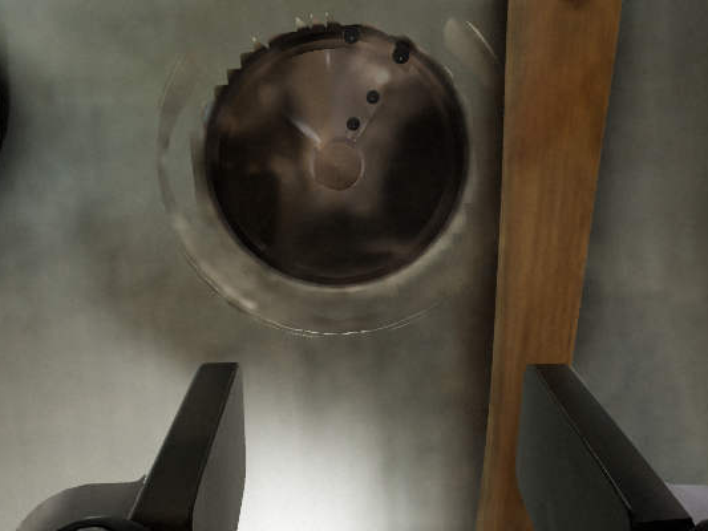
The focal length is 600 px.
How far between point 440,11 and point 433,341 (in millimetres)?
107

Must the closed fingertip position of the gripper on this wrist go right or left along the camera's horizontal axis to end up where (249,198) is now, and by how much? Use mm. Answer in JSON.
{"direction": "left", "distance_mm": 42}

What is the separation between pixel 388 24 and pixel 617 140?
82 mm

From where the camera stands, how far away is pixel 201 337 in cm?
19.9

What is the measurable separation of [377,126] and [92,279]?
111 millimetres

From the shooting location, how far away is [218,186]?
20.7 cm

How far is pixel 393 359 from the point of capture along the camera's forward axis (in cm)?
19.9

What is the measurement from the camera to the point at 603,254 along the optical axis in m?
0.20

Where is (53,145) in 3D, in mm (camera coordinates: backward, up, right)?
(-195, 39, -98)

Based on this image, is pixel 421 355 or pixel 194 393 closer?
pixel 194 393

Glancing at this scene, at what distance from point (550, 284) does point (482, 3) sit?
9.4cm

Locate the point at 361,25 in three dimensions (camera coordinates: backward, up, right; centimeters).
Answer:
(-19.9, 7.9, 0.3)

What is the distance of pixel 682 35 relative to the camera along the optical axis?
194 millimetres

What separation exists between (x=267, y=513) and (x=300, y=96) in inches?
5.60

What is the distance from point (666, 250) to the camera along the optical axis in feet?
0.64

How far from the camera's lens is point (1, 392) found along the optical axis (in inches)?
7.76

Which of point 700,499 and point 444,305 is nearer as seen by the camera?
point 700,499

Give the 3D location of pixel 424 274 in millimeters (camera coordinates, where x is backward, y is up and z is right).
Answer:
(-198, -3, 23)

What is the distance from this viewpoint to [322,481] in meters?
0.20

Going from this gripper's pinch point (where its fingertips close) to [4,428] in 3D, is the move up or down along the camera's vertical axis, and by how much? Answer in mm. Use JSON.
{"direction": "down", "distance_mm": 30}

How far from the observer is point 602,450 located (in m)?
0.07

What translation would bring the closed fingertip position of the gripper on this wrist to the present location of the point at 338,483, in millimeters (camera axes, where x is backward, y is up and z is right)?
(-99, -48, -10)

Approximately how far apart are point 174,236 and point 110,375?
1.99 inches

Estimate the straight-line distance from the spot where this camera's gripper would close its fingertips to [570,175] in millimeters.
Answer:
103
